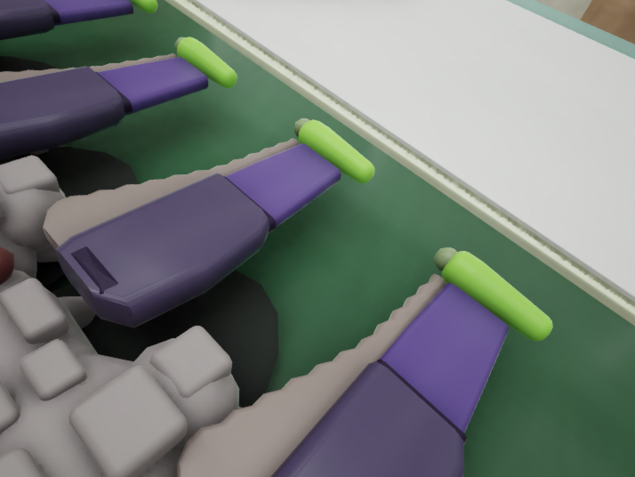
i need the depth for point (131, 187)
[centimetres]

about 14.3cm

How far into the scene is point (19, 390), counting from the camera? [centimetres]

about 9.4cm

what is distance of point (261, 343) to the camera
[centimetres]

about 14.6cm

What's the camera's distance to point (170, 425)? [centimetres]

about 9.1cm

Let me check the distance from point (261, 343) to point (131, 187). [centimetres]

about 6.8cm

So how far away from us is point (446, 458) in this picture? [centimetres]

about 10.1cm

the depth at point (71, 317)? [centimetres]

about 12.3cm

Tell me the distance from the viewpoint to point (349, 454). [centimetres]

about 9.6cm

